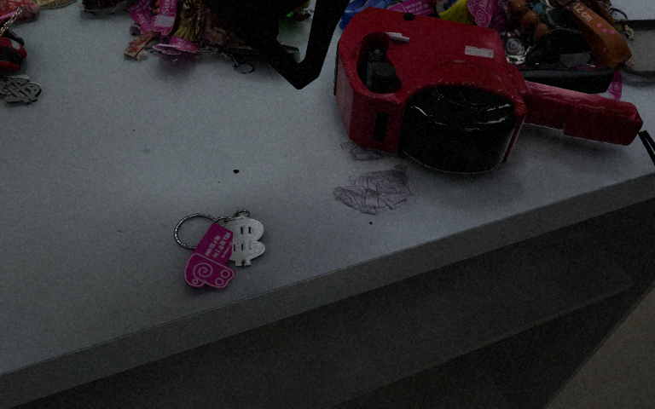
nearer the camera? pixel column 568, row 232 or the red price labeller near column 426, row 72 the red price labeller near column 426, row 72
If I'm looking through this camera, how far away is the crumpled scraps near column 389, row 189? 40.0 cm
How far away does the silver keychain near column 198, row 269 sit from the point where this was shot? 34.4 cm
